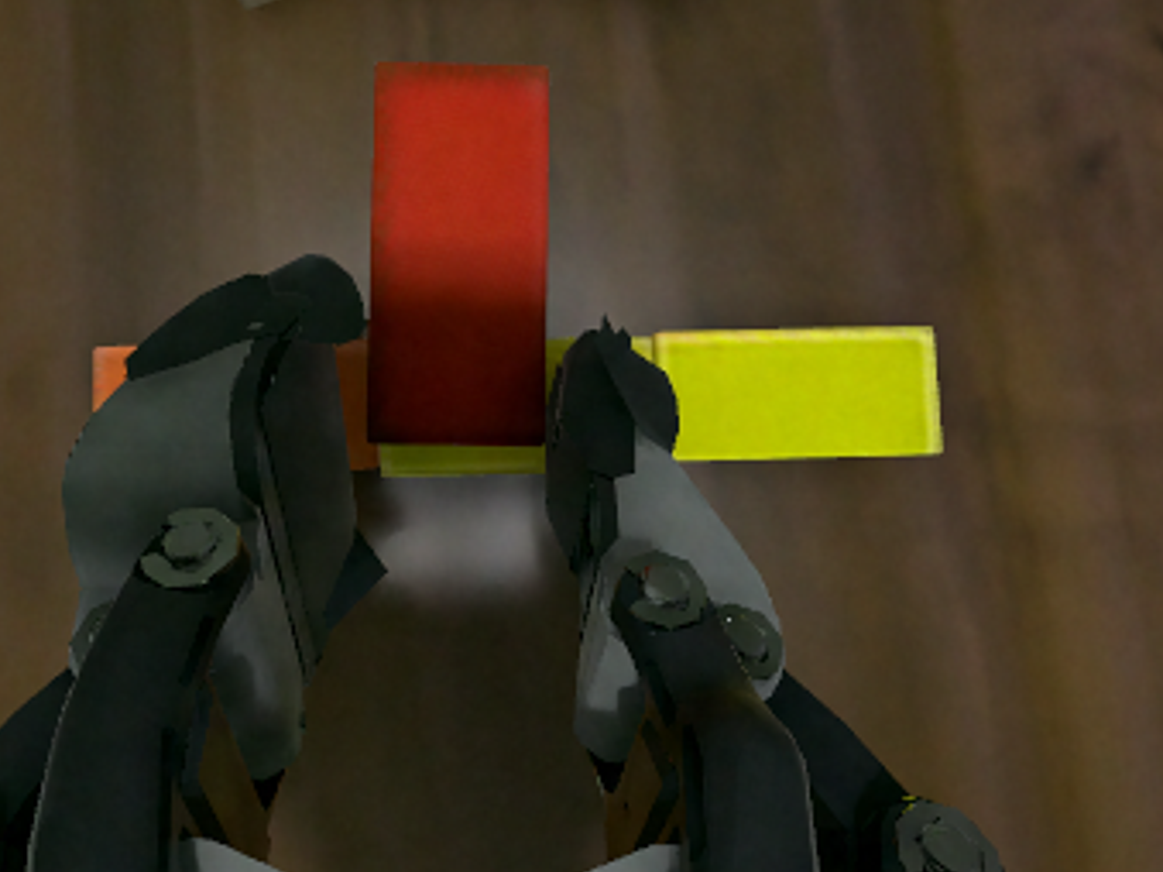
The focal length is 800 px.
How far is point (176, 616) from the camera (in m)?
0.069
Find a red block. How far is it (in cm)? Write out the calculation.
Position in the image: (482, 235)
Edge pixels: (457, 62), (457, 446)
Size in pixels = 446 - 62 = 384 px
Real size: about 6.2 cm
Distance from the camera = focal length * real size / size in pixels = 800 * 6.2 / 384 = 12.9 cm
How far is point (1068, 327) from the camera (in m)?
0.191
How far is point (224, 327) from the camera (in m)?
0.089
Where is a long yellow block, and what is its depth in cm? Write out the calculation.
Position in the image: (818, 413)
Edge pixels: (794, 329), (797, 455)
Size in pixels = sqrt((797 - 794)^2 + (455 - 329)^2) = 126 px
Real size: about 2.7 cm
Distance from the camera = focal length * real size / size in pixels = 800 * 2.7 / 126 = 17.1 cm
